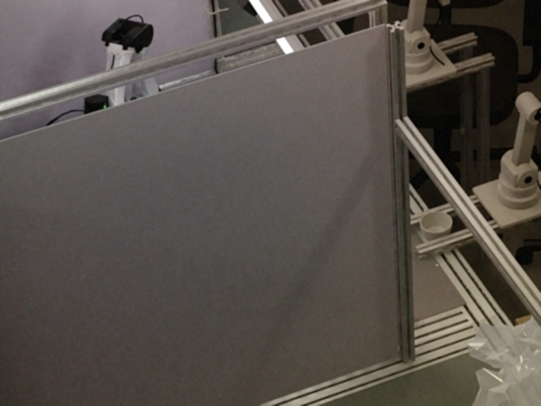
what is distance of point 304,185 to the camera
Roughly 4.19 m
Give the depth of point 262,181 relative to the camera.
Roughly 4.14 m
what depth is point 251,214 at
Roughly 4.18 m
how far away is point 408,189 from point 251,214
Roughly 0.37 m
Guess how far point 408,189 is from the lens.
Roughly 4.28 m
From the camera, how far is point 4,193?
Roughly 3.89 m
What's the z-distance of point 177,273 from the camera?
Roughly 4.21 m
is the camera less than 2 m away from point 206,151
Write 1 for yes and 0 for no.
0
